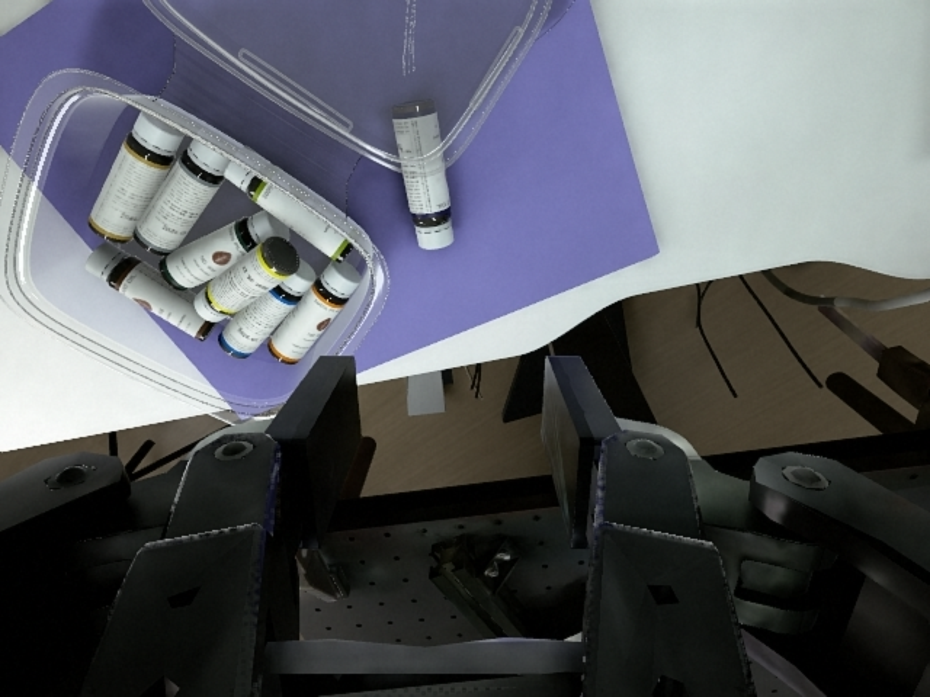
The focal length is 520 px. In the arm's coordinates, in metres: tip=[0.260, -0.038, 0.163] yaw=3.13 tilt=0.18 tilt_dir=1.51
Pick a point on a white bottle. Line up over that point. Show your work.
White bottle: at (422, 201)
Where the gripper would land: (462, 179)
Error right in the image ~ -0.022 m
Error up in the image ~ -0.007 m
Image right, in the arm's axes = (cos(yaw), sin(yaw)) = (cos(3.13), sin(3.13)) = (-1.000, 0.012)
Image up, in the arm's axes = (-sin(yaw), cos(yaw)) = (-0.012, -1.000)
Move = error right * image right + error up * image up = -0.022 * (-1.000, 0.012) + (-0.007) * (-0.012, -1.000) = (0.022, 0.007) m
New position = tip + move = (0.260, -0.038) + (0.022, 0.007) = (0.282, -0.031) m
Distance to move = sqrt(0.022**2 + 0.007**2) = 0.023 m
Lined up before moving (within 0.02 m)? 0.023 >= 0.02, so no
